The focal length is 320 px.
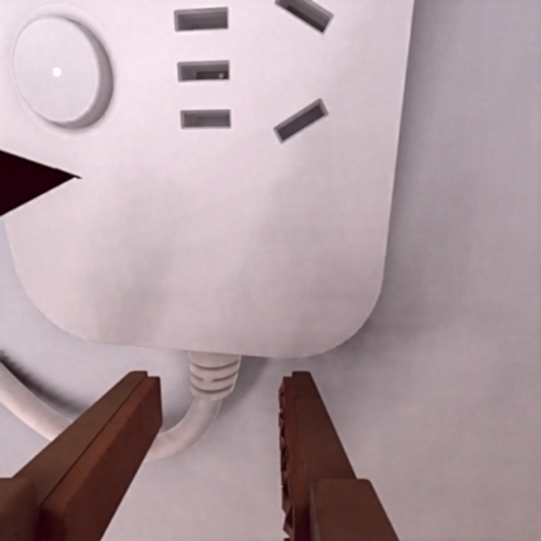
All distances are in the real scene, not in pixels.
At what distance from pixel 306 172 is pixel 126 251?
0.111 ft

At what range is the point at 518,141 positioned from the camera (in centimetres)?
7.0

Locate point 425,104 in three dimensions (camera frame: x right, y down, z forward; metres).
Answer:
(0.034, -0.037, 0.071)

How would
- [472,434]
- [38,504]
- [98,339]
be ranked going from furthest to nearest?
[472,434] → [98,339] → [38,504]

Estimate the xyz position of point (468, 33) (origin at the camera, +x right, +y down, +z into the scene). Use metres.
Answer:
(0.041, -0.049, 0.066)

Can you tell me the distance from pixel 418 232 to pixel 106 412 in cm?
7.7

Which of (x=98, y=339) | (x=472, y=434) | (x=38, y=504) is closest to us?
(x=38, y=504)

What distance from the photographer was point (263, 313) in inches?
2.20

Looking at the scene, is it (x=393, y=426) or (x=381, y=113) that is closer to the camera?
(x=381, y=113)

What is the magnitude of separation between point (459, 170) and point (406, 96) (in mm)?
21

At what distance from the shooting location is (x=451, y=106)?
7.0 centimetres

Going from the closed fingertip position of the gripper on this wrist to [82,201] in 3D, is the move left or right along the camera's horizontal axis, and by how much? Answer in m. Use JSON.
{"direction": "left", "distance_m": 0.020}

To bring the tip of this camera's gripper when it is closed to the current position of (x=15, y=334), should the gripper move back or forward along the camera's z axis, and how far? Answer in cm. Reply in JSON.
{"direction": "forward", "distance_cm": 3.1}

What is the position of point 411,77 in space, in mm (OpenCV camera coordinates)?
(31, -42, 70)

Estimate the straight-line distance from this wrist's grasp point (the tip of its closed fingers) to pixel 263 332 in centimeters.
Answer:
2.7

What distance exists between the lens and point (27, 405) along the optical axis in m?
0.101

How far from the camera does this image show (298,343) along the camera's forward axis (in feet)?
0.185

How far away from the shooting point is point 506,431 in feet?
0.295

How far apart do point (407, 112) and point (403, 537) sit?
5.06 inches

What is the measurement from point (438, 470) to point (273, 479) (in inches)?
2.02

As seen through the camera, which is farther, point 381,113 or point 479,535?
point 479,535

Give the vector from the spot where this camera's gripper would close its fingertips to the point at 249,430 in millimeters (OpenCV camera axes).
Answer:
(5, 21, 29)

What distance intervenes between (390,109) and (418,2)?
42mm

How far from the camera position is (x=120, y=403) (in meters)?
0.060

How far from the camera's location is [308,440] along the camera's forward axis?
5.0 cm

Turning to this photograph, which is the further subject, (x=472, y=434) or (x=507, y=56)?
(x=472, y=434)

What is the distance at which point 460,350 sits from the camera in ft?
0.280
